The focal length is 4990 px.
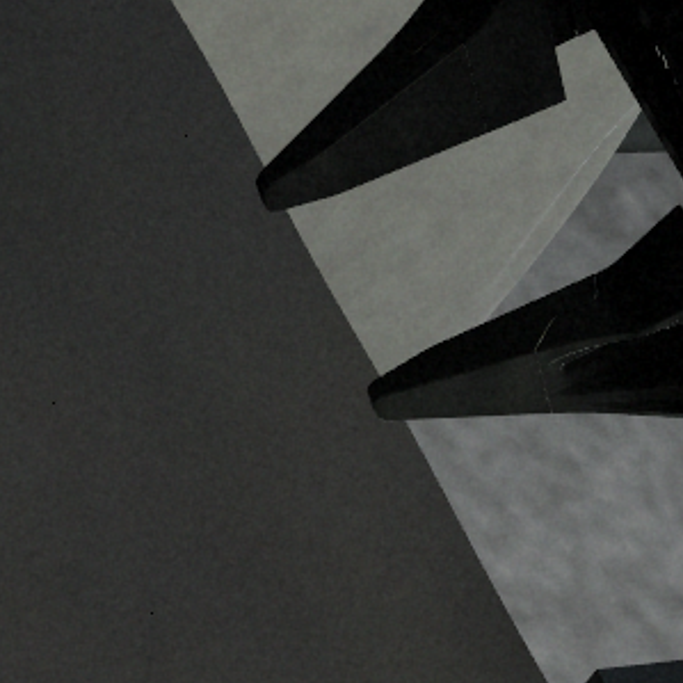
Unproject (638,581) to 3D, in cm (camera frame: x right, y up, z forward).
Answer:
(16.0, -12.9, 268.8)

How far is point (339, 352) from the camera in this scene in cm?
143.5

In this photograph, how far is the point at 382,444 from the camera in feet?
4.650

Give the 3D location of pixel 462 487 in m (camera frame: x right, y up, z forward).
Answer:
(0.065, -0.078, 2.667)

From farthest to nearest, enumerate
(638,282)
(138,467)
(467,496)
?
1. (467,496)
2. (138,467)
3. (638,282)

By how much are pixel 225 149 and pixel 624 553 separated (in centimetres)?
125.3

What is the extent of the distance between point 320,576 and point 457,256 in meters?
1.162

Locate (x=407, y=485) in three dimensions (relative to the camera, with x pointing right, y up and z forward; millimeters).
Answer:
(19, -41, 1411)

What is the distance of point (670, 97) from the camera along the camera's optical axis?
1019mm

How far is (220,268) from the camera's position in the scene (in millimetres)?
1433

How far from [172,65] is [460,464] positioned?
3.965 ft

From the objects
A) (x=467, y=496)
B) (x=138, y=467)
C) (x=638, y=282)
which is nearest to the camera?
(x=638, y=282)

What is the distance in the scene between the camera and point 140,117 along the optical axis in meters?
1.461

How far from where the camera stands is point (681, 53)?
1.008 metres

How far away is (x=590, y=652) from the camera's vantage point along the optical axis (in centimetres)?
263.0

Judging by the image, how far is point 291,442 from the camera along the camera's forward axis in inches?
55.05

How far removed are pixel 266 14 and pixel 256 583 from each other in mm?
926

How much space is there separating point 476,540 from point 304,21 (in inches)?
18.02

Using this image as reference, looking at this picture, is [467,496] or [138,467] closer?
[138,467]

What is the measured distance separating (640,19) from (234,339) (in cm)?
40.9

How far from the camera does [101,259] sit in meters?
1.410

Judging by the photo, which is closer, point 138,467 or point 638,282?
point 638,282
